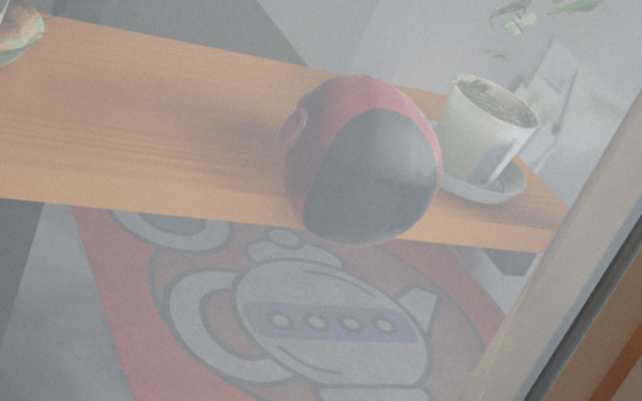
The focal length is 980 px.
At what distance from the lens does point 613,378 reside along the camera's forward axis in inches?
39.54

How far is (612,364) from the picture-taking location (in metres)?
1.007

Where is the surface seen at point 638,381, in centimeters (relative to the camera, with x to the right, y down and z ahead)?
(32.5, 18.6, 100.4)

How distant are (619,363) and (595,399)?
5.0 cm

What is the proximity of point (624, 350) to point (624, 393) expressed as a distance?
1.85 inches

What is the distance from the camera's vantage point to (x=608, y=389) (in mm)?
1008

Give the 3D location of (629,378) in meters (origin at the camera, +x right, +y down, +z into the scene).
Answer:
(0.313, 0.181, 0.994)

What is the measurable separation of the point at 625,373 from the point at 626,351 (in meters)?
0.023

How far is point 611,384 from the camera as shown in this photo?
100.5 centimetres

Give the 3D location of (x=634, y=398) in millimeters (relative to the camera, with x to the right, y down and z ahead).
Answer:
(327, 206, 1020)

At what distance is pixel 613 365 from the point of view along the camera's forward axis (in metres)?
1.006

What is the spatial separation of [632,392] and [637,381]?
1.6 cm

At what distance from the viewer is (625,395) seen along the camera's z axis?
1.010 m

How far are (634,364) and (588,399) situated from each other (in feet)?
0.235

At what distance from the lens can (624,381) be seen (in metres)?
0.993

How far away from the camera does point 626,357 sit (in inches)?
39.07

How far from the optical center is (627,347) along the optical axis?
0.993 metres

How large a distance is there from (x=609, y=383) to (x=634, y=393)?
1.27 inches
